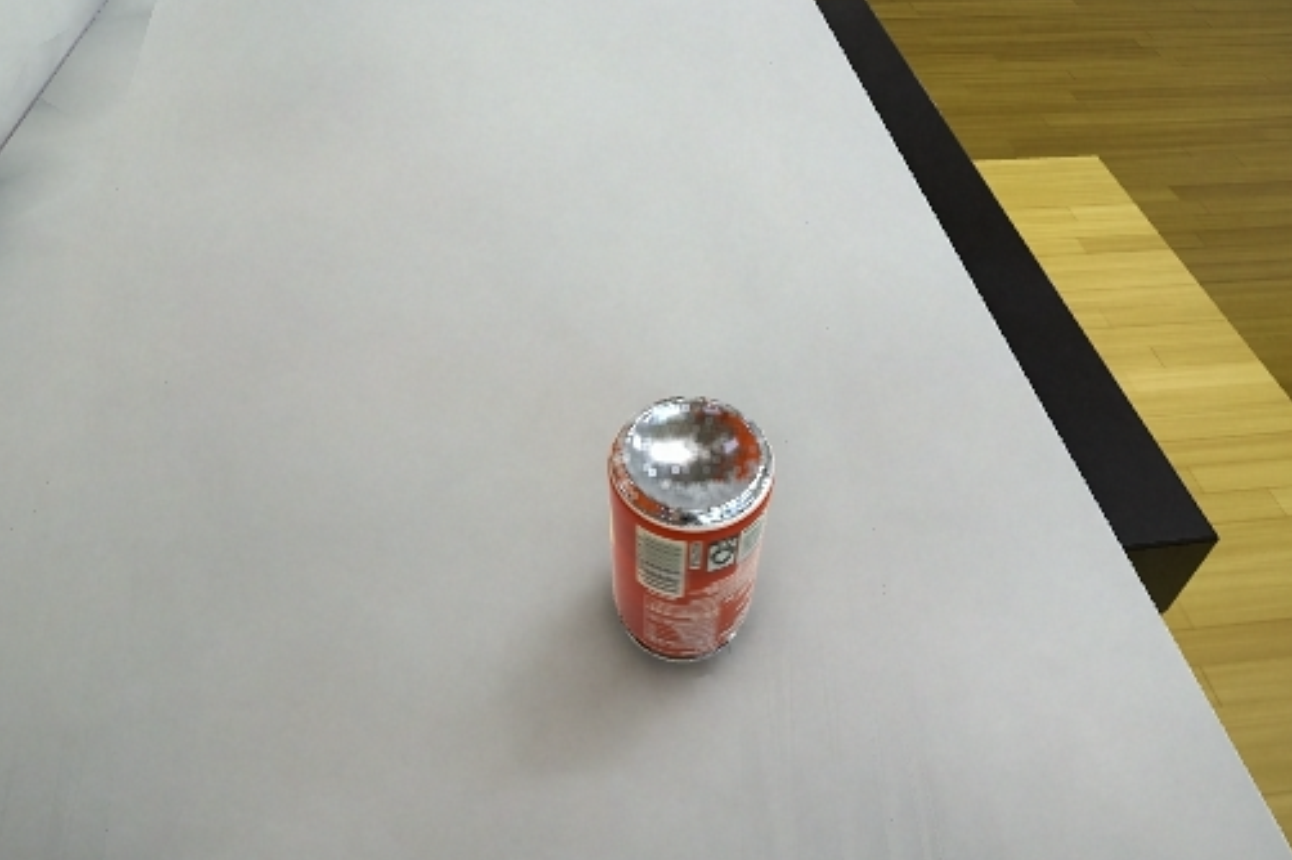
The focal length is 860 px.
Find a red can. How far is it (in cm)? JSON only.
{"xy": [688, 451], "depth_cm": 29.7}
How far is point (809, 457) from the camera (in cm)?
41.6
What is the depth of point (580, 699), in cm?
33.2
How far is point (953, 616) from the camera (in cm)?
36.0
